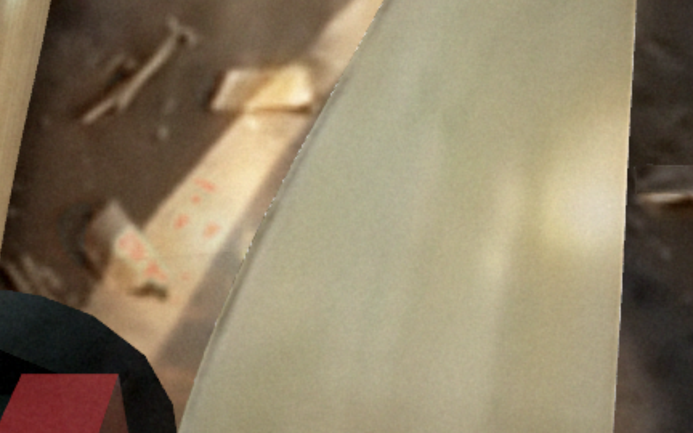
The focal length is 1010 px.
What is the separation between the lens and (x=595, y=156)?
143mm

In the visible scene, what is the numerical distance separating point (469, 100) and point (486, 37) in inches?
0.56

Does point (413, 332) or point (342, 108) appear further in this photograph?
point (342, 108)

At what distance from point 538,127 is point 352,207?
0.031m

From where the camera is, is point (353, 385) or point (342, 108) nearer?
point (353, 385)

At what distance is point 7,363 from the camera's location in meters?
0.029

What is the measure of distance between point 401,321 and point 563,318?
2.1 cm

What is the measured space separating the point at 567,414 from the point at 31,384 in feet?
0.336

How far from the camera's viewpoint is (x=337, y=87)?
152 mm

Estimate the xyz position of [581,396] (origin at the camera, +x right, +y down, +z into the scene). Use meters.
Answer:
(0.029, 0.022, 0.123)

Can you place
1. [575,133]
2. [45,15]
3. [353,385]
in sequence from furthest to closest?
1. [45,15]
2. [575,133]
3. [353,385]

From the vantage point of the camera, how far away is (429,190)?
0.459ft

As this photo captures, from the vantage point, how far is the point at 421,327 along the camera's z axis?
0.128 m

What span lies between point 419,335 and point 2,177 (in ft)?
0.320

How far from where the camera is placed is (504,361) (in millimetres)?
125

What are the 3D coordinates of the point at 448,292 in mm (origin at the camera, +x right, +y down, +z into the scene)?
(13, 10, 130)

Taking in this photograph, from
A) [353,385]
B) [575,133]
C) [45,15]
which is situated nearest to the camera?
[353,385]

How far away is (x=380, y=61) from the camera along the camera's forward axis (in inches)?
6.11

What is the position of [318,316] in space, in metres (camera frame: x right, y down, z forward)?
(-0.004, 0.013, 0.128)

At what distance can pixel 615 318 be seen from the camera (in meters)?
0.128

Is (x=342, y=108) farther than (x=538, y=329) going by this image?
Yes

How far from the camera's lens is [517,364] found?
12.5 centimetres
